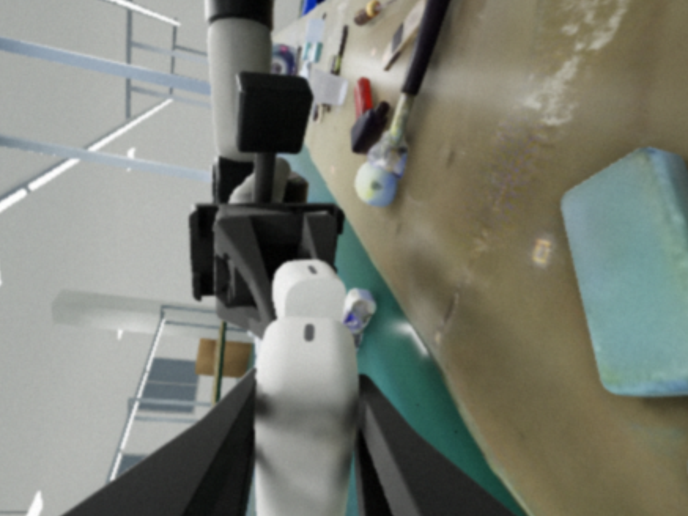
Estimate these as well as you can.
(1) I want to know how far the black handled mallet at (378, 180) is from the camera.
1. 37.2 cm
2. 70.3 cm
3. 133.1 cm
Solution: 1
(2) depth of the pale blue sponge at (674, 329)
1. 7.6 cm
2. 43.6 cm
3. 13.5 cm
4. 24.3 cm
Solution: 3
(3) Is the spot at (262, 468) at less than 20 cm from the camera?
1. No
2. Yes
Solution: 2
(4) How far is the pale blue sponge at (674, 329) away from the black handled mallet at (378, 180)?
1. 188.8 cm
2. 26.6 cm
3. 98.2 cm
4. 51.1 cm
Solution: 2
